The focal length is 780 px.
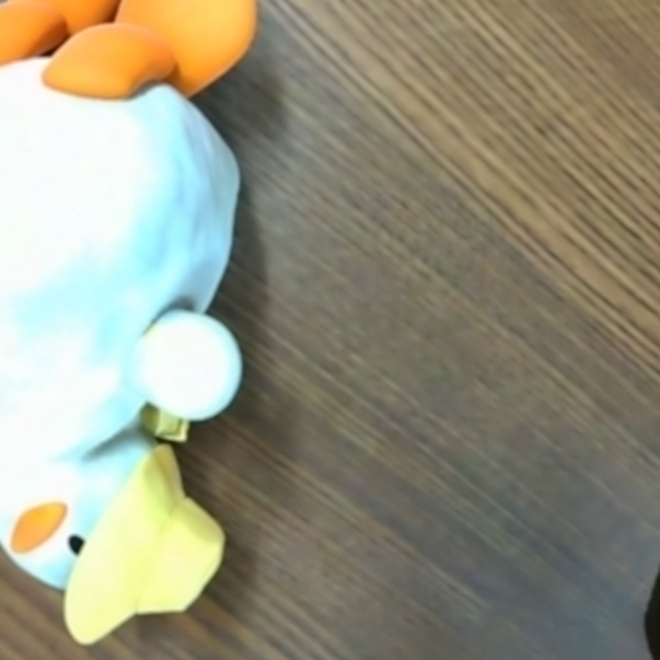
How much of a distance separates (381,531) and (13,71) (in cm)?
15.4

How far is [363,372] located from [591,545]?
3.47 inches

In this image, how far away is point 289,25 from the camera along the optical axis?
0.683 feet

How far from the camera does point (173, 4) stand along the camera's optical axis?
6.63 inches

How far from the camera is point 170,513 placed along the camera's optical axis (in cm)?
18.0

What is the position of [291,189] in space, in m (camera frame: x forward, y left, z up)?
(0.214, 0.011, 0.037)

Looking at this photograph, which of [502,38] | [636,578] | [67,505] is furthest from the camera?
[636,578]

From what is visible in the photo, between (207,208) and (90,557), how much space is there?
0.264 feet

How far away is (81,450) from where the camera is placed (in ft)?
0.562

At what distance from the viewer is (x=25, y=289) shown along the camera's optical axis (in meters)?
0.136

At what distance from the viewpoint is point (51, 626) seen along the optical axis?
22.1 centimetres

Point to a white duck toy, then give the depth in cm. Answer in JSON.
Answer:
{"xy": [69, 180], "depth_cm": 13.6}

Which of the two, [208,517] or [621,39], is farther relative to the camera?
[621,39]

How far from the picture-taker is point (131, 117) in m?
0.144

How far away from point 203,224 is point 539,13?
0.114 metres

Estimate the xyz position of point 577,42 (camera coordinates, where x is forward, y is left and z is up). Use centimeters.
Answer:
(21.7, -6.4, 7.4)

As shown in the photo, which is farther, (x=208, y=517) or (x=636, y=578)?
(x=636, y=578)

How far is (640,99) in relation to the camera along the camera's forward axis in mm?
221
